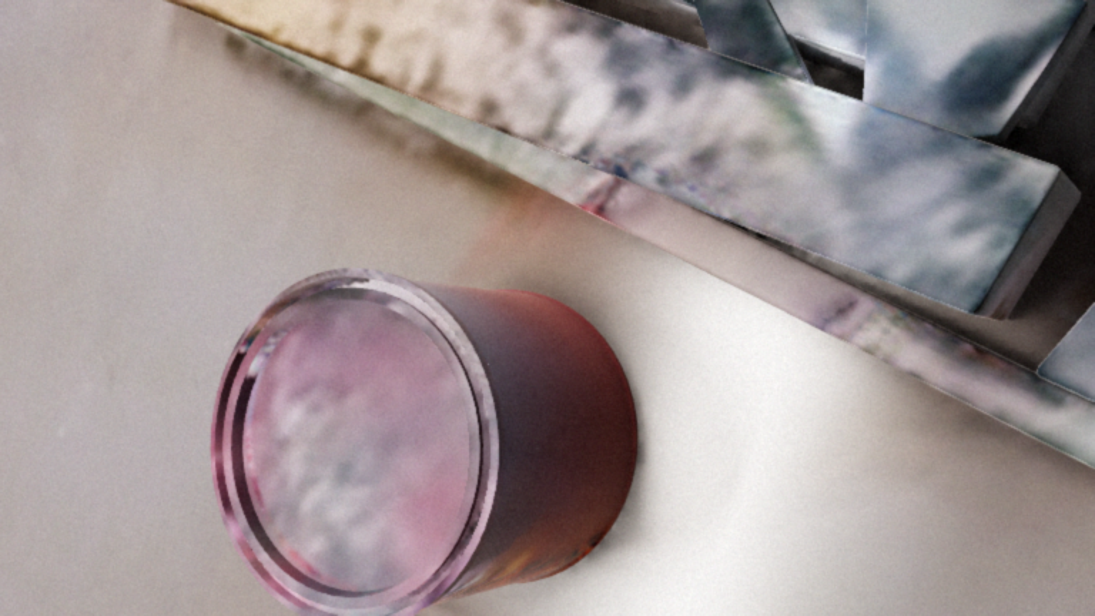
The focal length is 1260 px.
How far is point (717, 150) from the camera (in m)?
0.320
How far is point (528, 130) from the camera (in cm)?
34.7
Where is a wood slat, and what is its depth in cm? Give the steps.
Pixel: (582, 79)
Edge pixels: (598, 169), (645, 28)
Apparent span = sqrt((645 - 598)^2 + (169 - 28)^2) = 149 px
Real span: about 3.9 cm
Distance = focal length * real span / apparent span = 1260 * 3.9 / 149 = 33.0 cm
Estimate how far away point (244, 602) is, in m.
0.446
